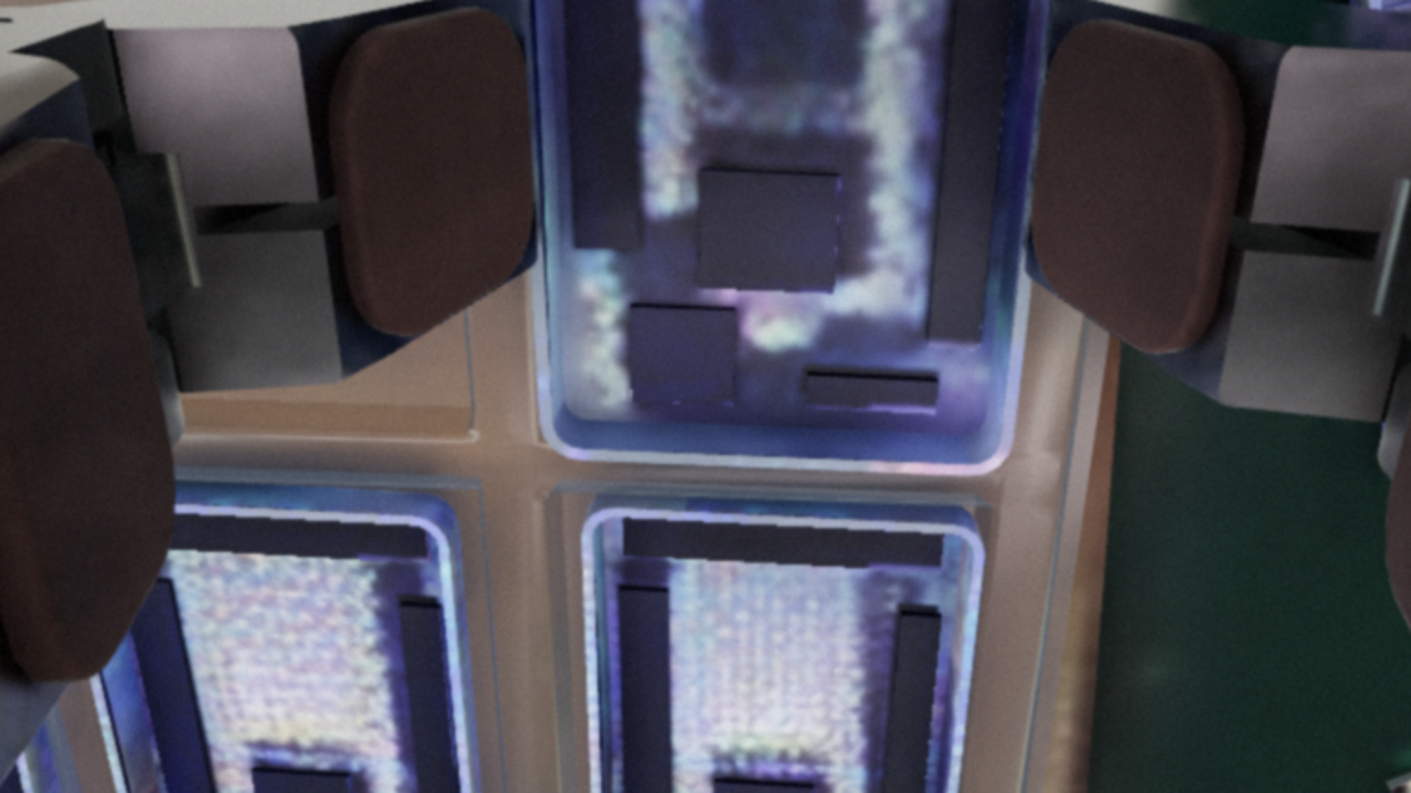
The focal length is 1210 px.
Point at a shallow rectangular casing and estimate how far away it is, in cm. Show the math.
Location: (223, 737)
Edge pixels: (104, 743), (475, 712)
Size in pixels = sqrt((475 - 104)^2 + (743 - 712)^2) = 372 px
Actual size ≈ 6.8 cm
Depth = focal length * actual size / size in pixels = 1210 * 6.8 / 372 = 22.1 cm
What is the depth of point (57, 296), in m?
0.068
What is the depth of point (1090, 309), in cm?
12.7
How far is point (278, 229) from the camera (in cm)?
10.8
